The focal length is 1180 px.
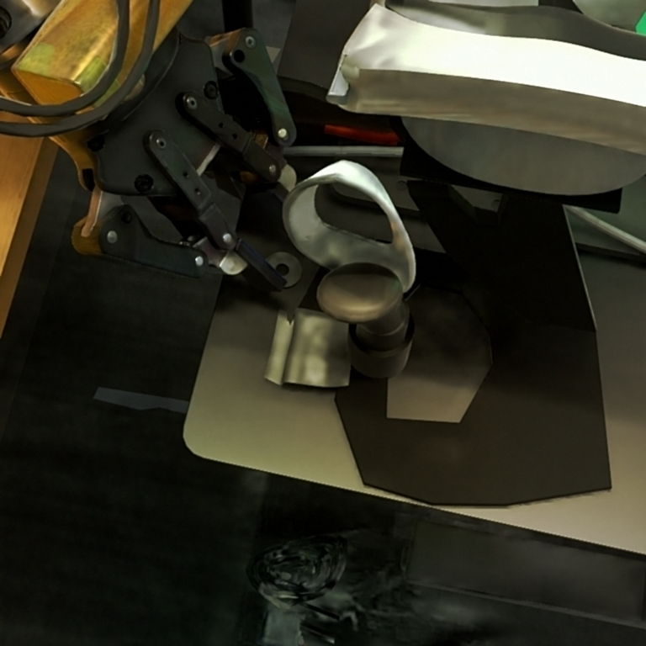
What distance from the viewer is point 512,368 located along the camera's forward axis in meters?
0.594

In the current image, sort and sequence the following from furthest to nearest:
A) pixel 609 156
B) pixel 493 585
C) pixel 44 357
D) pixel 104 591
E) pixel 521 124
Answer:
pixel 44 357 → pixel 104 591 → pixel 493 585 → pixel 609 156 → pixel 521 124

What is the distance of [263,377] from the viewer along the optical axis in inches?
23.44

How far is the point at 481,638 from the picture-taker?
4.499 ft

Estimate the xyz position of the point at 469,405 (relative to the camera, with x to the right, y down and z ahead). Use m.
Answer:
(0.073, 0.041, 0.587)

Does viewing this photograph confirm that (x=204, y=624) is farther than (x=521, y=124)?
Yes

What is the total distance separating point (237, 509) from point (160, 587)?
12.9cm

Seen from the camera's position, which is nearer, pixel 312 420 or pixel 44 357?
pixel 312 420

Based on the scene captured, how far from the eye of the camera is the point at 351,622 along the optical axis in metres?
1.375

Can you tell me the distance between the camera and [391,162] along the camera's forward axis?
62.7 cm

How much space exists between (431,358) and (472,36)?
217mm

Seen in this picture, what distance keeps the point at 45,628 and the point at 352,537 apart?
0.373 metres

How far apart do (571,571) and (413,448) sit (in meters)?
0.789

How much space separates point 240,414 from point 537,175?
0.209 meters

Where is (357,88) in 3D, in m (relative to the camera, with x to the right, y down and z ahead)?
(0.012, -0.084, 0.420)

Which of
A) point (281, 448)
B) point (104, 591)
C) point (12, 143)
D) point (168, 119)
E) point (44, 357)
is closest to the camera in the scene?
point (168, 119)

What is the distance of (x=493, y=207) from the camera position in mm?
620

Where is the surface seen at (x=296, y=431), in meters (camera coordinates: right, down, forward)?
(-0.013, 0.054, 0.586)

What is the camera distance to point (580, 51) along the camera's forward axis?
1.344 ft

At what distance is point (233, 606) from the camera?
1.379 meters

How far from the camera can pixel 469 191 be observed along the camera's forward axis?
0.621 meters

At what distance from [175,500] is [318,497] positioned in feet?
0.568

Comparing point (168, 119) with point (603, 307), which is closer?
point (168, 119)
